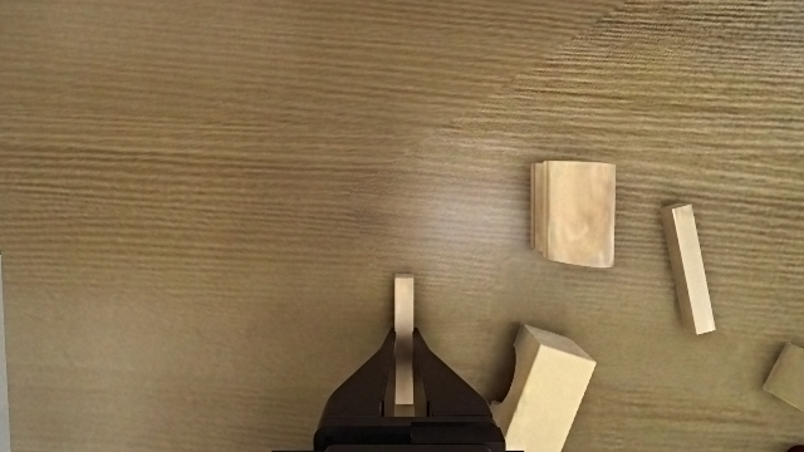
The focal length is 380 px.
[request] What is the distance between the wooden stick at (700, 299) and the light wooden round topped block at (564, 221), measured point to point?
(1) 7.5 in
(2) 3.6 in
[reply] 2
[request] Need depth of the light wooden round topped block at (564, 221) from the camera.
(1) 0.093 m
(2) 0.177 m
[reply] 2
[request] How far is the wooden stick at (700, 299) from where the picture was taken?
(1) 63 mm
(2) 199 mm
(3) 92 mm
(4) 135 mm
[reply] 2
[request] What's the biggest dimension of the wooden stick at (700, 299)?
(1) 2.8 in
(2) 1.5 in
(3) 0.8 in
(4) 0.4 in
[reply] 1
